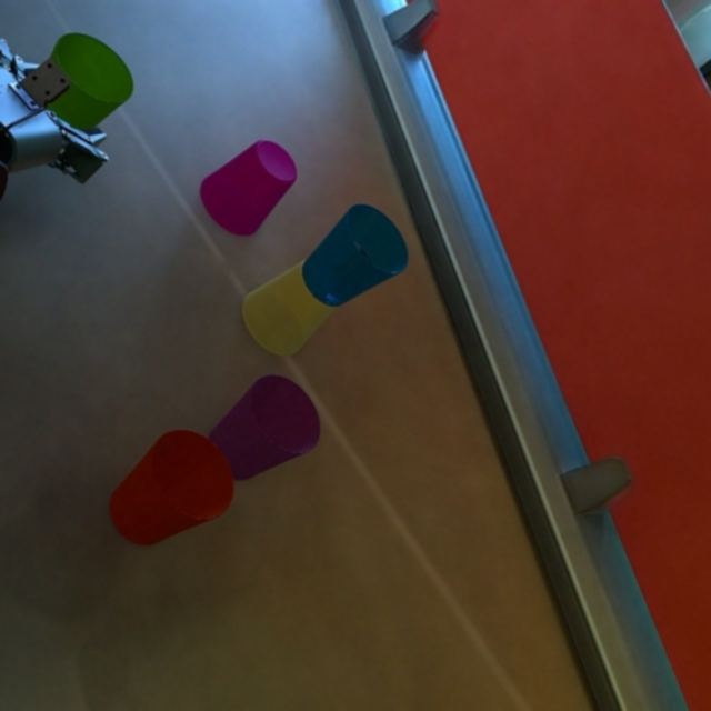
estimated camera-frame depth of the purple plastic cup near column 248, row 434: 0.990m.
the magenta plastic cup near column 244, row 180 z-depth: 1.175m.
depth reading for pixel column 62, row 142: 0.976m.
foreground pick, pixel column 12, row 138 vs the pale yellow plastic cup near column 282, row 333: Pixel column 12, row 138.
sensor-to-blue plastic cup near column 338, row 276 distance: 1.083m.
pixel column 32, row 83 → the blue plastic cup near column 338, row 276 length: 0.320m.
